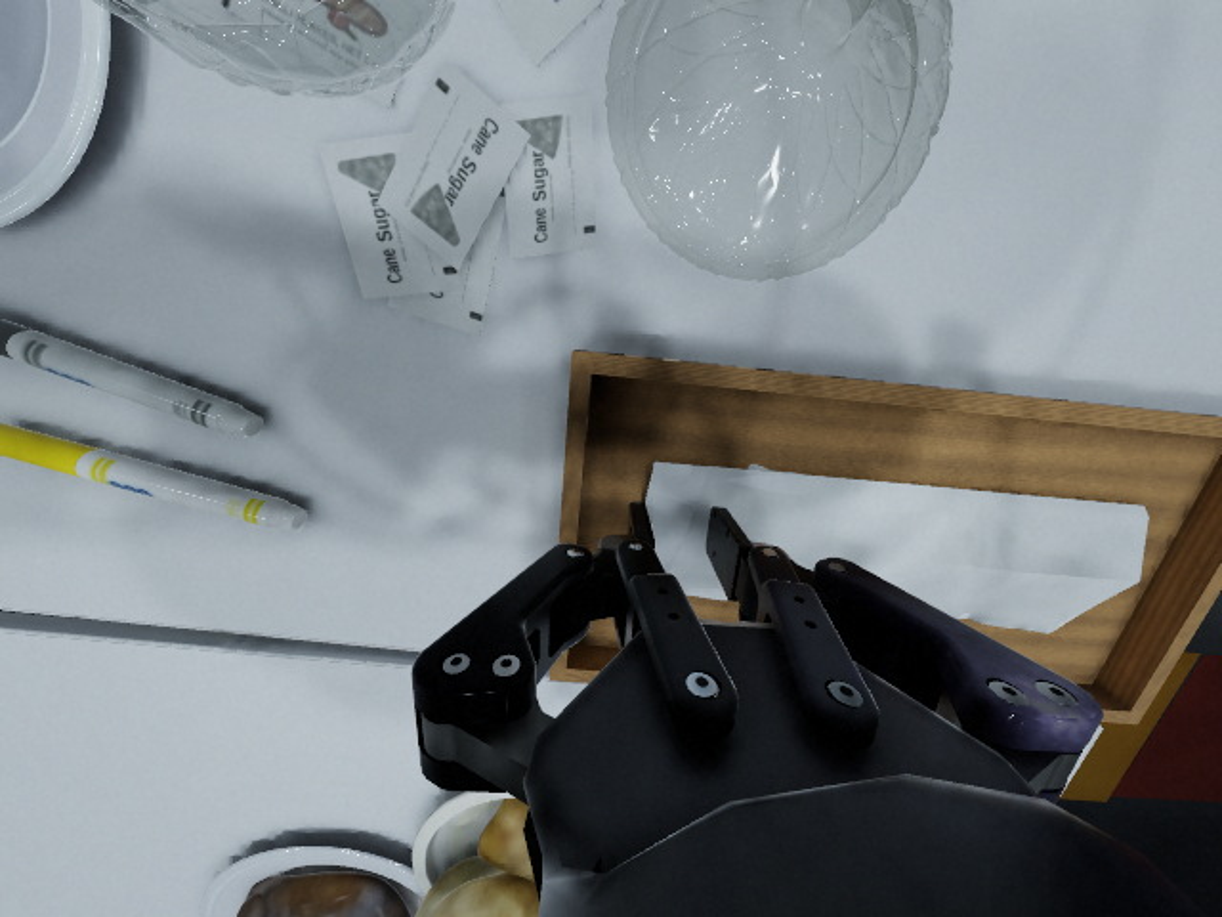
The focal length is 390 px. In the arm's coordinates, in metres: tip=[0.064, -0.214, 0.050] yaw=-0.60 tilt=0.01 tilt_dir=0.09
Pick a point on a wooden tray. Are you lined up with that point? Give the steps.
Wooden tray: at (1167, 616)
Going straight down, the gripper lands at: (670, 511)
Gap right in the image ≈ 0.250 m
Gap up in the image ≈ -0.040 m
Image right, in the arm's axes = (cos(yaw), sin(yaw)) = (cos(-0.60), sin(-0.60)) = (0.825, -0.565)
Image up, in the arm's axes = (-sin(yaw), cos(yaw)) = (0.565, 0.825)
Move = gap right · image right + gap up · image up = 0.250 · (0.825, -0.565) + (-0.040) · (0.565, 0.825) = (0.184, -0.174) m
New position = tip + move = (0.064, -0.214) + (0.184, -0.174) = (0.248, -0.388) m
Length of the move = √(0.184² + (-0.174)²) = 0.253 m
Lined up (within 0.02 m)? 0.253 ≥ 0.02, so no
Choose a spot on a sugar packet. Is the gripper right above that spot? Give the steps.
Sugar packet: at (539, 197)
Going straight down, the gripper lands at: (670, 511)
Gap right in the image ≈ -0.064 m
Gap up in the image ≈ 0.126 m
Image right, in the arm's axes = (cos(yaw), sin(yaw)) = (cos(-0.60), sin(-0.60)) = (0.825, -0.565)
Image up, in the arm's axes = (-sin(yaw), cos(yaw)) = (0.565, 0.825)
Move = gap right · image right + gap up · image up = -0.064 · (0.825, -0.565) + 0.126 · (0.565, 0.825) = (0.018, 0.140) m
New position = tip + move = (0.064, -0.214) + (0.018, 0.140) = (0.082, -0.074) m
Length of the move = √(0.018² + 0.140²) = 0.141 m
Lined up (within 0.02 m)? 0.141 ≥ 0.02, so no
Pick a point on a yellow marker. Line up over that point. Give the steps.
Yellow marker: at (180, 491)
Going straight down, the gripper lands at: (670, 511)
Gap right in the image ≈ -0.224 m
Gap up in the image ≈ -0.004 m
Image right, in the arm's axes = (cos(yaw), sin(yaw)) = (cos(-0.60), sin(-0.60)) = (0.825, -0.565)
Image up, in the arm's axes = (-sin(yaw), cos(yaw)) = (0.565, 0.825)
Move = gap right · image right + gap up · image up = -0.224 · (0.825, -0.565) + (-0.004) · (0.565, 0.825) = (-0.187, 0.123) m
New position = tip + move = (0.064, -0.214) + (-0.187, 0.123) = (-0.123, -0.091) m
Length of the move = √((-0.187)² + 0.123²) = 0.224 m
Lined up before moving (within 0.02 m)? 0.224 ≥ 0.02, so no
